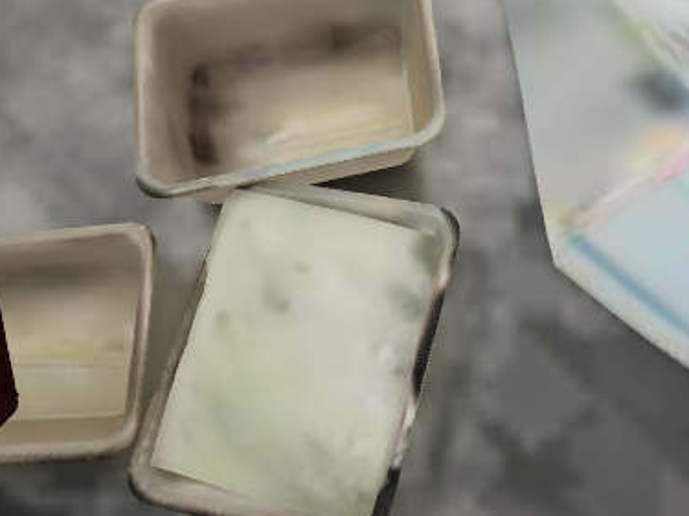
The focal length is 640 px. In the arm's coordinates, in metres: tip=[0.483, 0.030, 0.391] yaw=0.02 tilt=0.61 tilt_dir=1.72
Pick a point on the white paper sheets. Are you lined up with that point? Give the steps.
White paper sheets: at (623, 52)
Spot straight below the gripper: (434, 415)
Gap right in the image: about 0.119 m
Gap up in the image: about 0.228 m
Image right, in the arm's axes = (cos(yaw), sin(yaw)) = (cos(0.02), sin(0.02)) = (1.000, 0.020)
Image up, in the arm's axes = (-sin(yaw), cos(yaw)) = (-0.020, 1.000)
Move = gap right * image right + gap up * image up = 0.119 * (1.000, 0.020) + 0.228 * (-0.020, 1.000) = (0.114, 0.230) m
Goal = tip + move = (0.483, 0.030) + (0.114, 0.230) = (0.597, 0.260) m
Distance to move = sqrt(0.114^2 + 0.230^2) = 0.257 m
Lined up (within 0.02 m)? 0.257 >= 0.02, so no
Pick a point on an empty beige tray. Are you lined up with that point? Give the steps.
Empty beige tray: at (305, 48)
Spot straight below the gripper: (434, 415)
Gap right in the image: about -0.085 m
Gap up in the image: about 0.235 m
Image right, in the arm's axes = (cos(yaw), sin(yaw)) = (cos(0.02), sin(0.02)) = (1.000, 0.020)
Image up, in the arm's axes = (-sin(yaw), cos(yaw)) = (-0.020, 1.000)
Move = gap right * image right + gap up * image up = -0.085 * (1.000, 0.020) + 0.235 * (-0.020, 1.000) = (-0.090, 0.233) m
Goal = tip + move = (0.483, 0.030) + (-0.090, 0.233) = (0.393, 0.263) m
Distance to move = sqrt((-0.090)^2 + 0.233^2) = 0.250 m
Lined up (within 0.02 m)? 0.250 >= 0.02, so no
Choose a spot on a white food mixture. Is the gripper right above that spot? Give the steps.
White food mixture: at (302, 357)
Spot straight below the gripper: (434, 415)
Gap right in the image: about -0.065 m
Gap up in the image: about 0.026 m
Image right, in the arm's axes = (cos(yaw), sin(yaw)) = (cos(0.02), sin(0.02)) = (1.000, 0.020)
Image up, in the arm's axes = (-sin(yaw), cos(yaw)) = (-0.020, 1.000)
Move = gap right * image right + gap up * image up = -0.065 * (1.000, 0.020) + 0.026 * (-0.020, 1.000) = (-0.066, 0.025) m
Goal = tip + move = (0.483, 0.030) + (-0.066, 0.025) = (0.417, 0.055) m
Distance to move = sqrt((-0.066)^2 + 0.025^2) = 0.071 m
Lined up (within 0.02 m)? 0.071 >= 0.02, so no
